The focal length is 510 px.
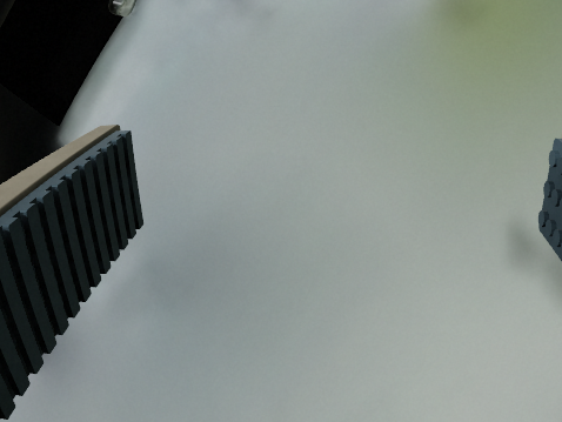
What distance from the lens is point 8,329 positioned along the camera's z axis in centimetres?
5.5

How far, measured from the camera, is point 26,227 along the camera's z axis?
0.195 ft

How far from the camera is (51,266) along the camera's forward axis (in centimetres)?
6.4

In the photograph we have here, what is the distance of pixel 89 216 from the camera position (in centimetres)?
7.7

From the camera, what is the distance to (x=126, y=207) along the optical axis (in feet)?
0.296

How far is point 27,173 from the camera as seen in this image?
69mm

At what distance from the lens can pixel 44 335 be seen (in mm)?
61

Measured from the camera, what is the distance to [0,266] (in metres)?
0.053
